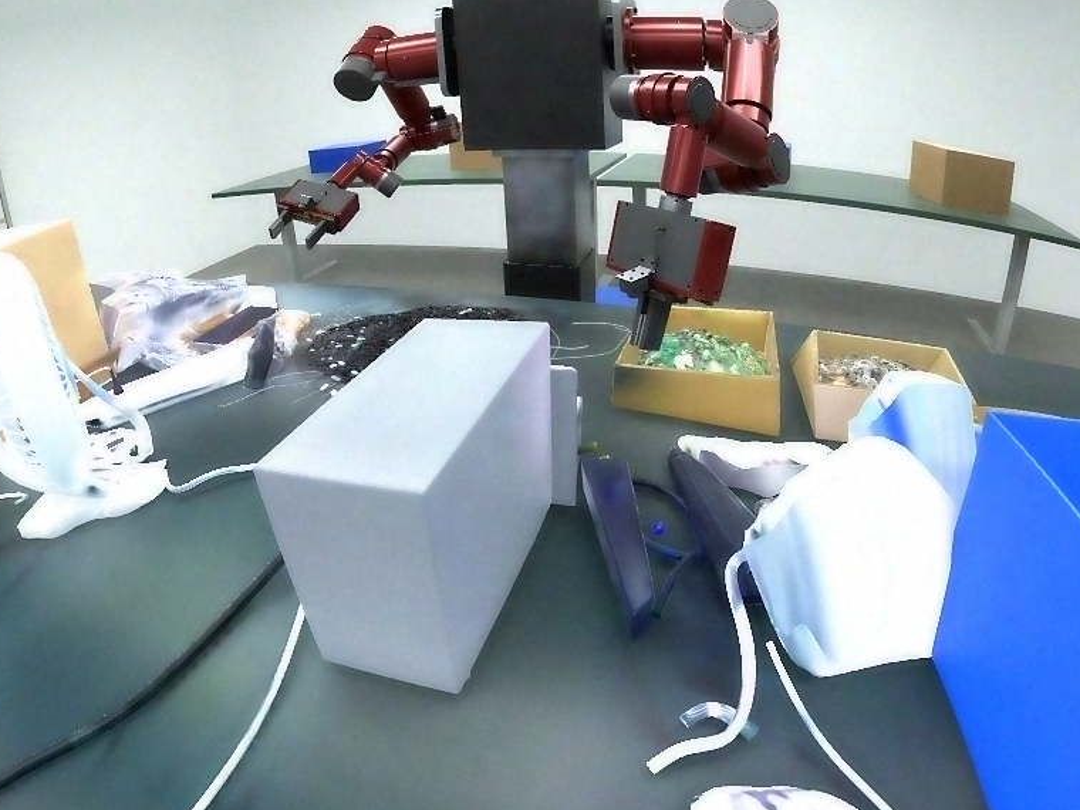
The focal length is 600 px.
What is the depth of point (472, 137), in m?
1.109
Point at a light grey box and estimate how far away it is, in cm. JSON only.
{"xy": [353, 500], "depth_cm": 31.9}
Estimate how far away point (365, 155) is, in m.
1.276
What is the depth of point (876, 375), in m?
0.644
